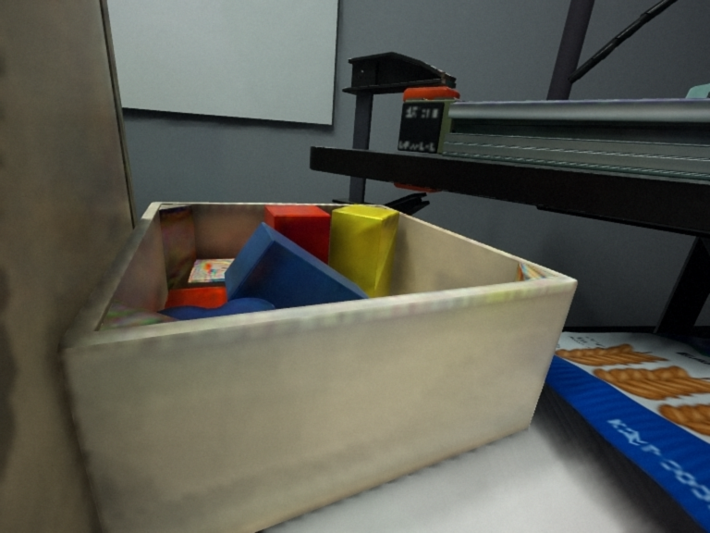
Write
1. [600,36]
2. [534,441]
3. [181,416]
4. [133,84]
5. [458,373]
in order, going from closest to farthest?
[181,416] → [458,373] → [534,441] → [133,84] → [600,36]

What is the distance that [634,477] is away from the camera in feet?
0.36

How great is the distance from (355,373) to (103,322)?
52 mm

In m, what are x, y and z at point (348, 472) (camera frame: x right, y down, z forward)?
(-0.002, 0.056, 0.091)

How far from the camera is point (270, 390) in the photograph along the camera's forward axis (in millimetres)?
71

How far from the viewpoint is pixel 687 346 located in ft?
0.53

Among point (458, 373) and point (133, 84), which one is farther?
point (133, 84)

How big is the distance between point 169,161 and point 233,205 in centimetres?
119.7

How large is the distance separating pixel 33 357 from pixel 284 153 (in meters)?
1.25

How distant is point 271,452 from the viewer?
77 millimetres

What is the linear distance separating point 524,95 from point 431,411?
147.2 centimetres

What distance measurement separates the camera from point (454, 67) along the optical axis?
3.866ft

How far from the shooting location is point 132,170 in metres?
1.16

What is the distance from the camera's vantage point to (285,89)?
43.76 inches

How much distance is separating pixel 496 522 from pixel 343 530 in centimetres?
4.3

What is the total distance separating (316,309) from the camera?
0.07 meters

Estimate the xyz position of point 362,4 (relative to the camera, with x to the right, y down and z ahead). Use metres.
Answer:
(0.026, -0.854, 1.077)

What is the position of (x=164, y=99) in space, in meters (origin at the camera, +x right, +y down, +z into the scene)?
(-0.620, -0.542, 1.075)

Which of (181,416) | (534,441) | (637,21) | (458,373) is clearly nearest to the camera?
(181,416)

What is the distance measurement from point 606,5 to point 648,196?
159.3 centimetres

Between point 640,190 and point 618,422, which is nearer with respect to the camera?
point 618,422

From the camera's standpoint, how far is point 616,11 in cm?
118.6

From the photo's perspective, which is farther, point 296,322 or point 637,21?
point 637,21
